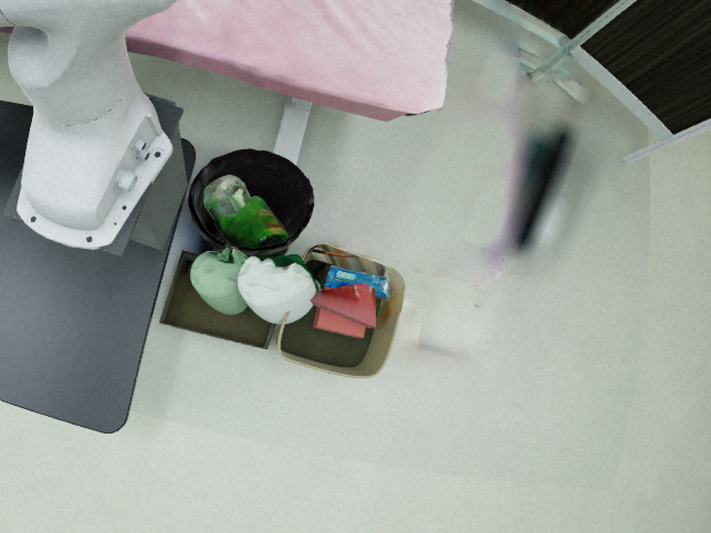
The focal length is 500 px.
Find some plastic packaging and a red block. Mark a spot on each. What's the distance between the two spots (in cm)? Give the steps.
Plastic packaging: at (230, 186), depth ~ 108.0 cm
Red block: at (338, 303), depth ~ 109.4 cm
Offset in the image plane ~ 34.7 cm
Depth offset = 109.4 - 108.0 = 1.4 cm
Straight-line distance = sqrt(offset in the image plane**2 + depth offset**2) = sqrt(34.7**2 + 1.4**2) = 34.7 cm
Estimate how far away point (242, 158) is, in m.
1.085
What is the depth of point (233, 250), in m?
1.034
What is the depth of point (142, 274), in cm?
112.9
